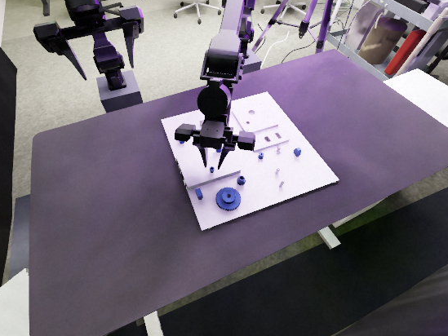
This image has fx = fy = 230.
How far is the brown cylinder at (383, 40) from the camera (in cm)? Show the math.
Real size ≈ 18.2 cm
Endpoints: (369, 31), (394, 47)
Apparent size = √((394 − 369)² + (47 − 31)²) = 30 px
Depth = focal length × real size ÷ apparent size = 230 × 18.2 ÷ 30 = 139.5 cm
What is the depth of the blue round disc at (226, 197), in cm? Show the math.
Real size ≈ 6.1 cm
Endpoints: (219, 190), (237, 207)
Apparent size = √((237 − 219)² + (207 − 190)²) = 25 px
Depth = focal length × real size ÷ apparent size = 230 × 6.1 ÷ 25 = 56.1 cm
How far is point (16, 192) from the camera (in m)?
1.58
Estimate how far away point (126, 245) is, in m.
0.53
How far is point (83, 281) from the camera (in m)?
0.49
